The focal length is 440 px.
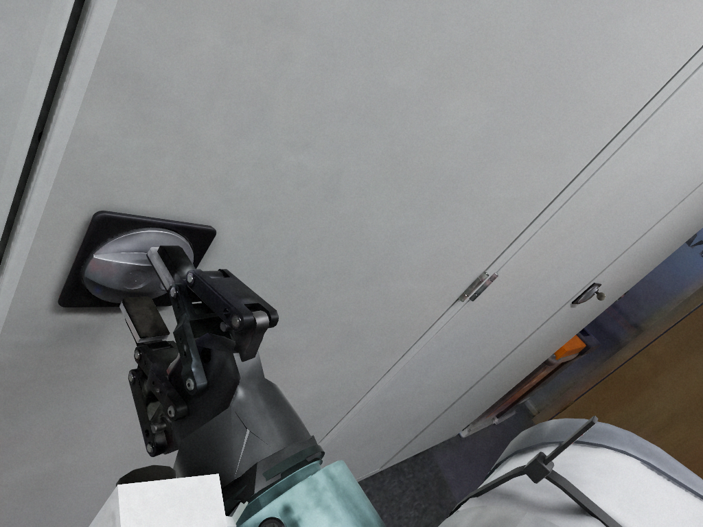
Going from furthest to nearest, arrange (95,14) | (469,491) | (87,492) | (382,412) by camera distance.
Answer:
1. (469,491)
2. (382,412)
3. (87,492)
4. (95,14)

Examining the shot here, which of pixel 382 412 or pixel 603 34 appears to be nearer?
pixel 603 34

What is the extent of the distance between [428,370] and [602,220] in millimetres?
476

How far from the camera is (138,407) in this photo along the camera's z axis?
0.29 m

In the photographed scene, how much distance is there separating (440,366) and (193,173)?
850 mm

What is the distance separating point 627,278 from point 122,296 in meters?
1.62

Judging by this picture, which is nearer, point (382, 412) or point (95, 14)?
point (95, 14)

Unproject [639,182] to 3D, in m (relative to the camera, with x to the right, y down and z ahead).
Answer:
(0.536, -0.150, 0.821)

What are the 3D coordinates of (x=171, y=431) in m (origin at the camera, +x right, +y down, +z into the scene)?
(-0.116, 0.109, 0.286)

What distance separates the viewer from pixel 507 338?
1.20 meters

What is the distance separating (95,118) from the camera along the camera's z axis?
0.24m

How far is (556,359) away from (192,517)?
6.636 ft

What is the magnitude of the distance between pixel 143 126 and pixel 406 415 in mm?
1122

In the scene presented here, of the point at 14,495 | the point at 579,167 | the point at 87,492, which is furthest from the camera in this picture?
the point at 579,167

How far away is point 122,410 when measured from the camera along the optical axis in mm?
451

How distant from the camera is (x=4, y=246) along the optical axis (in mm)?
283

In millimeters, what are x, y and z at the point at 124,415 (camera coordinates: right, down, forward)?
(-237, 159, 461)

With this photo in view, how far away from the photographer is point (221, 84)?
10.20 inches

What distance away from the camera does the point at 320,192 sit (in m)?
0.37

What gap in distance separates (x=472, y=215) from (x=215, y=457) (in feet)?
1.42

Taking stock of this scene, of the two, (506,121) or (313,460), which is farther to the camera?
(506,121)

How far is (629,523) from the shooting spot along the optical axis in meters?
0.16

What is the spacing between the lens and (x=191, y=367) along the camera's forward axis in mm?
249
